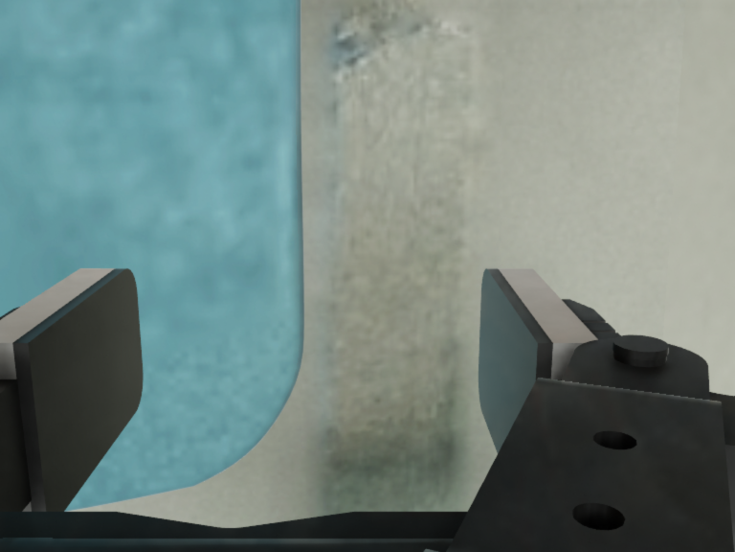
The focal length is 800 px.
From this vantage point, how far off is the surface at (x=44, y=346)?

Around 8.7 centimeters.

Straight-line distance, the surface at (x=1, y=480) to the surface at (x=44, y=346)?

Around 1.5 centimeters.

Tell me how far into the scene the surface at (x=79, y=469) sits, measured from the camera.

Around 9.7 centimeters.

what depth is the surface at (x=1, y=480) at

Around 8.0 centimeters.

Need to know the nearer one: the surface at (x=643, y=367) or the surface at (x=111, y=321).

The surface at (x=643, y=367).

